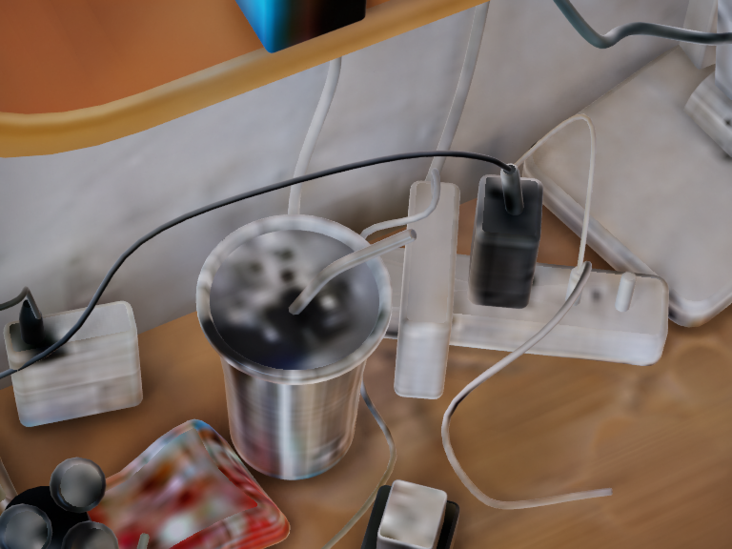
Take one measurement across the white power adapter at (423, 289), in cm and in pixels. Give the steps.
True size ≈ 2.5 cm
Edge pixels: (401, 287), (453, 292)
Size in pixels = √((453 − 401)² + (292 − 287)²) = 52 px
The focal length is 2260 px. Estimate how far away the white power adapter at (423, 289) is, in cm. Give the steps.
Depth = focal length × true size ÷ size in pixels = 2260 × 2.5 ÷ 52 = 108.7 cm
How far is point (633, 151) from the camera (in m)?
1.20
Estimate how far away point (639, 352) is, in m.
1.14
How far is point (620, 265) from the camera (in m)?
1.18
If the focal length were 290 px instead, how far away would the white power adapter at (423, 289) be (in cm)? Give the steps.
Depth = focal length × true size ÷ size in pixels = 290 × 2.5 ÷ 52 = 13.9 cm
